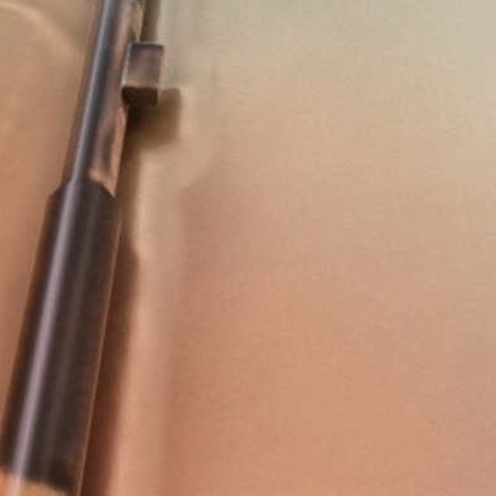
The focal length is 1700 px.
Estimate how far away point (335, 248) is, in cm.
23.8
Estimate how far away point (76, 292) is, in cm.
23.2
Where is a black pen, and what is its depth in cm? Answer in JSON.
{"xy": [30, 457], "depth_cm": 21.1}
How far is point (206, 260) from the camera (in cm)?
24.6
